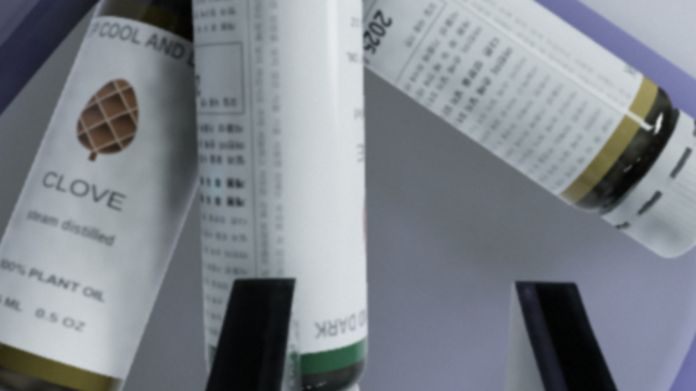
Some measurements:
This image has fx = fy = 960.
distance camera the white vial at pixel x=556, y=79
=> 144 mm
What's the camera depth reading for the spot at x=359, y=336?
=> 136 mm
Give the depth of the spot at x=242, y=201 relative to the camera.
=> 128 mm
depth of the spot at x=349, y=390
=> 140 mm
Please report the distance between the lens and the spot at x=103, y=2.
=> 145 mm
